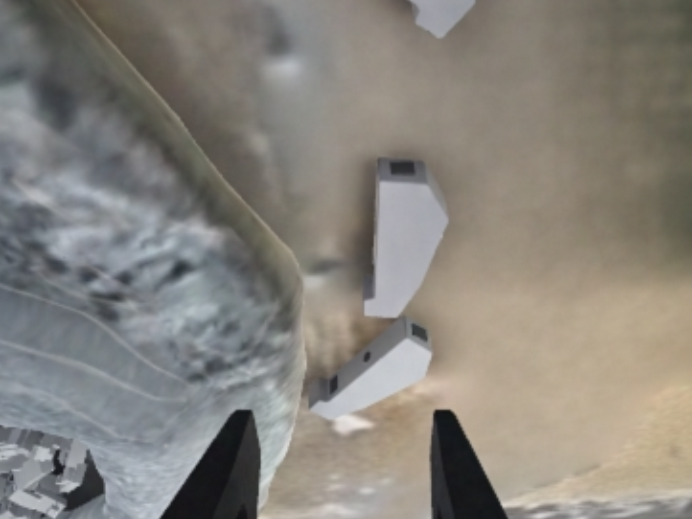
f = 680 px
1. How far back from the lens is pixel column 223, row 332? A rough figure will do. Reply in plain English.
The distance between the lens and pixel column 223, row 332 is 14 cm.
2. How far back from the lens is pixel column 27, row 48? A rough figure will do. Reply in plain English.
The distance between the lens and pixel column 27, row 48 is 11 cm.
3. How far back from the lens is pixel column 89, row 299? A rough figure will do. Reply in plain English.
The distance between the lens and pixel column 89, row 299 is 13 cm.
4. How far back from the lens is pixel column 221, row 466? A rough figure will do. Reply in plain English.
The distance between the lens and pixel column 221, row 466 is 10 cm.
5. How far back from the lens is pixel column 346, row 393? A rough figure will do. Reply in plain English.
The distance between the lens and pixel column 346, row 393 is 19 cm.
